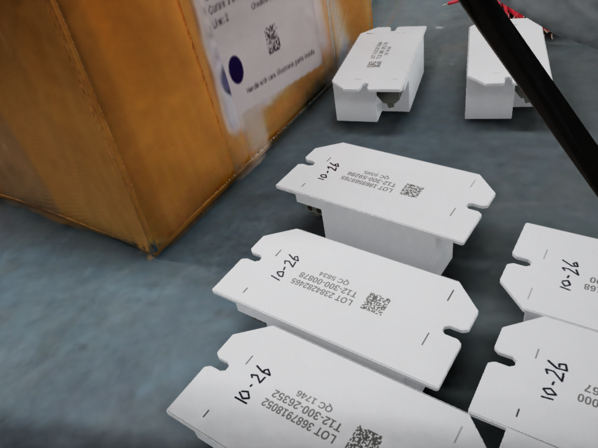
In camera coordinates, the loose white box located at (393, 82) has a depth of 29 centimeters.
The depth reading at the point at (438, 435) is 14 centimeters.
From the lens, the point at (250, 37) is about 27 centimeters away.
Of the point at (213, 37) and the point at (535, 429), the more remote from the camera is the point at (213, 37).
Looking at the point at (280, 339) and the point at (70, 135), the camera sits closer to the point at (280, 339).
